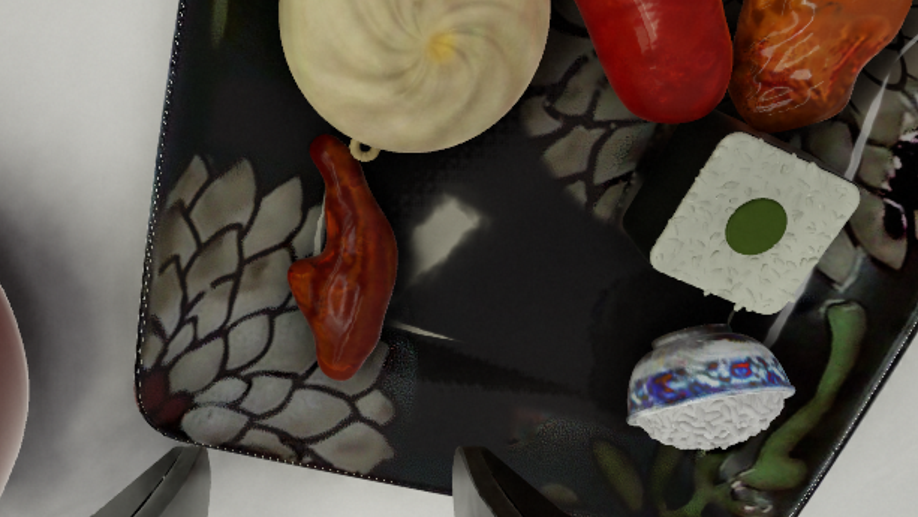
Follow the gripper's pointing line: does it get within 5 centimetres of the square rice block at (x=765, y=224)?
no
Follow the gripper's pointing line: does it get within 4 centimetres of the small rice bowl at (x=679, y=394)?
no
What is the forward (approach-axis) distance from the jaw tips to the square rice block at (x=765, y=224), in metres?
0.071 metres
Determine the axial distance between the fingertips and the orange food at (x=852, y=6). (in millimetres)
94 millimetres
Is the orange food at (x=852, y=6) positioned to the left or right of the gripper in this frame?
right
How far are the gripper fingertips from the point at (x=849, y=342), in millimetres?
165 millimetres
